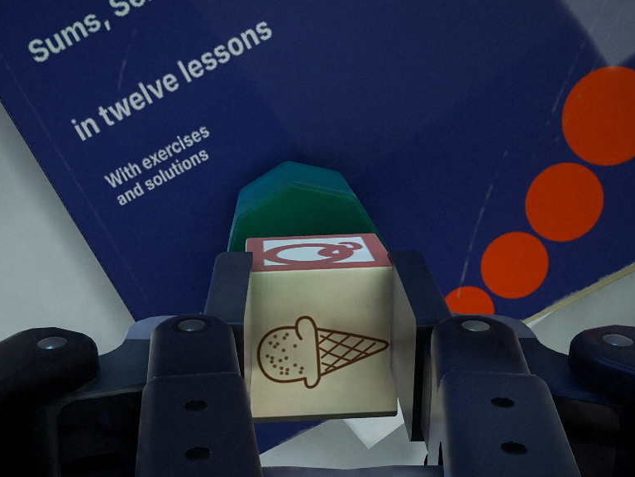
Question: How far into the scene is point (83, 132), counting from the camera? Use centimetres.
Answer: About 22.5 cm from the camera.

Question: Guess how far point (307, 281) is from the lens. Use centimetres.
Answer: Approximately 15.0 cm.

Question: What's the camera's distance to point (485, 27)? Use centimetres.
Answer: 22.8 cm from the camera.

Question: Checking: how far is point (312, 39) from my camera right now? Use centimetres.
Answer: Maybe 22.4 cm.

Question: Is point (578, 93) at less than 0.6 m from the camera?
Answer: Yes.

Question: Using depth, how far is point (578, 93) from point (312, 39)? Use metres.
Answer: Roughly 0.079 m in a straight line.

